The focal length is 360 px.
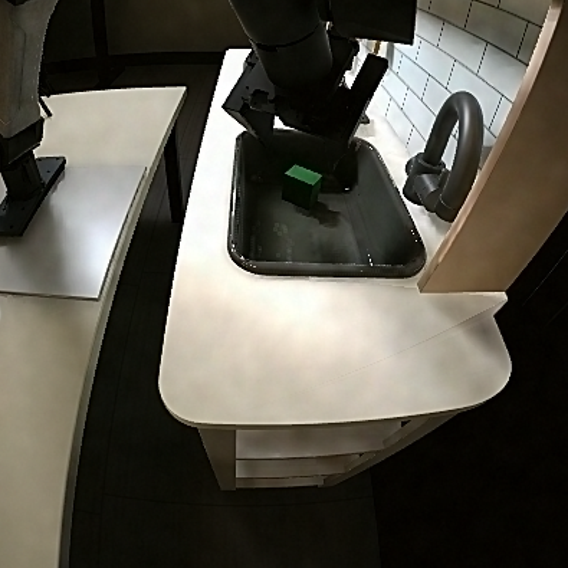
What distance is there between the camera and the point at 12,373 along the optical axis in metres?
0.303

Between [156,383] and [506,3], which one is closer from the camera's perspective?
[506,3]

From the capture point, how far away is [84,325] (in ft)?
1.173

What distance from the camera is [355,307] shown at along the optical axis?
0.266 m

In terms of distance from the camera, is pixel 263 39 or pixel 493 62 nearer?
pixel 263 39

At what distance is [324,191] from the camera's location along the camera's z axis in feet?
1.490

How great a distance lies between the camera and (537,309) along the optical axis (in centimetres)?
98.9

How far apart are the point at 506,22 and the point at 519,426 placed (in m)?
0.931

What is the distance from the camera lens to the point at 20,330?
1.106 feet

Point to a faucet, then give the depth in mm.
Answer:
[411,186], 351 mm

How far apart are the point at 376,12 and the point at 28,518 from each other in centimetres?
46.7

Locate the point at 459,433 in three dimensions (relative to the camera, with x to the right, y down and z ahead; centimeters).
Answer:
(42.6, 37.0, 74.9)

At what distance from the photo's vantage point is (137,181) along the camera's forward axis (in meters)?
0.518

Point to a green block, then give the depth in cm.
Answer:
[294,184], 40.9 cm

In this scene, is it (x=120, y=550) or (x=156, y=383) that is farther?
(x=156, y=383)

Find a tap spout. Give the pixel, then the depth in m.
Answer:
(459, 187), 0.228 m

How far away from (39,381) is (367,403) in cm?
32.3

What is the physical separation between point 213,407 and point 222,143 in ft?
1.016

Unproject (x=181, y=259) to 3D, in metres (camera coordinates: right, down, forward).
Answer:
(-0.081, -0.019, 0.275)

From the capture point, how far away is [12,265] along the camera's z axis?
0.383 metres
